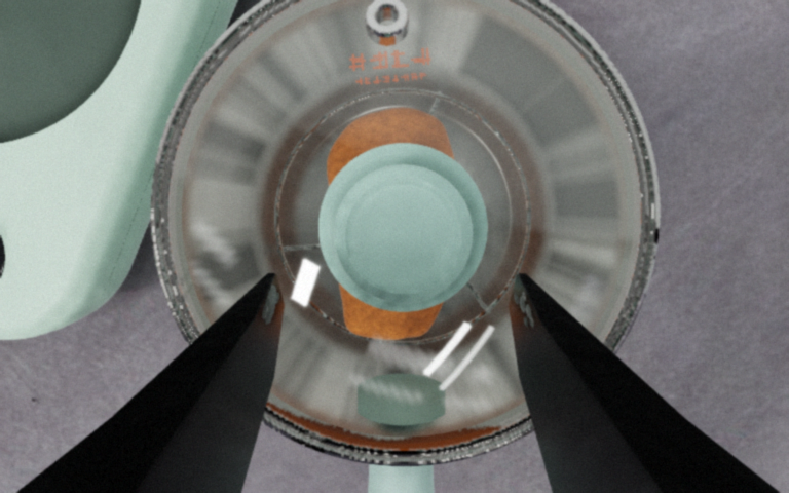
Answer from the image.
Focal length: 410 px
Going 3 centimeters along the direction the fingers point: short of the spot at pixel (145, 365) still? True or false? True
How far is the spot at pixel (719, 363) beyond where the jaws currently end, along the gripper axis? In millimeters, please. Around 75 millimeters forward.
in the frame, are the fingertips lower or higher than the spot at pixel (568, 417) The fingertips are higher in the frame.
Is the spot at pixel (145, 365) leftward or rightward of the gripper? Left, that's it.
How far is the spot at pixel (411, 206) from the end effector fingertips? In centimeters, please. Roughly 2.0 centimeters.
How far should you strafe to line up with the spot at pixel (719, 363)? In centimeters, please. It's 18.7 centimeters right.
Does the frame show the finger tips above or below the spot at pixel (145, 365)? In the frame, the finger tips are above the spot at pixel (145, 365).
